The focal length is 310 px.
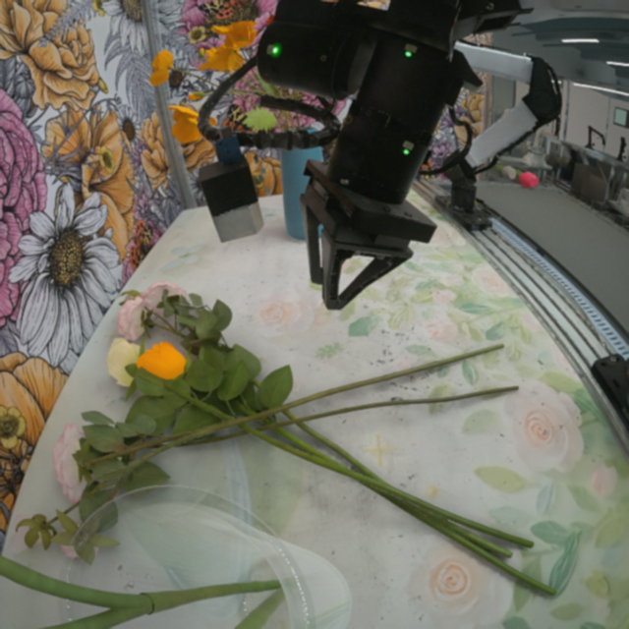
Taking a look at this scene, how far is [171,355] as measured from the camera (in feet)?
1.08

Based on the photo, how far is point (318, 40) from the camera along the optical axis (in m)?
0.14

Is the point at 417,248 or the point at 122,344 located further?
the point at 417,248

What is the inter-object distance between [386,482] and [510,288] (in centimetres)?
37.3

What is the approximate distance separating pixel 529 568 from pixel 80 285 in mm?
704

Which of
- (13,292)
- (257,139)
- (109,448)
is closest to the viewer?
(257,139)

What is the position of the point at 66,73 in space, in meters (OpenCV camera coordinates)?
(-0.461, -0.448, 0.322)

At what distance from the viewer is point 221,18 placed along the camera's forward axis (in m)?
0.58

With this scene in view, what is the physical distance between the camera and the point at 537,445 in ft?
0.78

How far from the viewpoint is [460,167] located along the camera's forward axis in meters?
0.60

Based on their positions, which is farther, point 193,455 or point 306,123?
point 306,123

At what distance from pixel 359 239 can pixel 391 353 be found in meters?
0.20

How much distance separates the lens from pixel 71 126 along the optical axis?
1.236ft

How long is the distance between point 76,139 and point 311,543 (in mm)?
702

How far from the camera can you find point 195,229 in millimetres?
735

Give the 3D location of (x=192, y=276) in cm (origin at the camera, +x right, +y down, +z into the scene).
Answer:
(-22.6, -7.0, 54.6)

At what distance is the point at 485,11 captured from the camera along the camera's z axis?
91 millimetres
